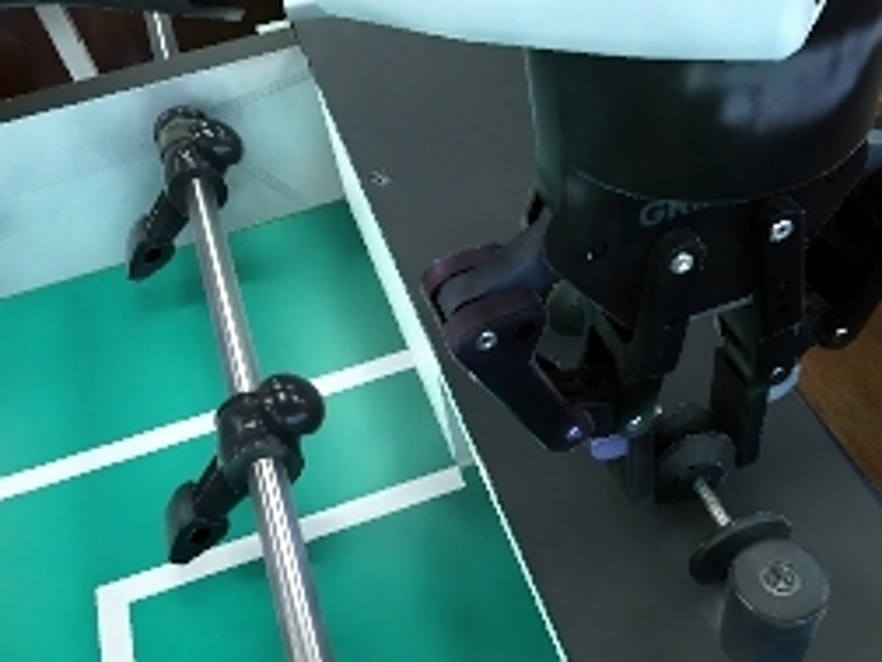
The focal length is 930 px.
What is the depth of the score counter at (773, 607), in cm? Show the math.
Real span ≈ 2.6 cm
Opposite edges: (725, 607), (825, 607)
Span in pixels = 825 - 725 = 100 px
Distance from the camera = focal length * real span / span in pixels = 930 * 2.6 / 100 = 24.2 cm
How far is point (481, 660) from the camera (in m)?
0.40
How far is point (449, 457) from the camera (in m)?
0.47
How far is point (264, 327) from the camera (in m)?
0.55
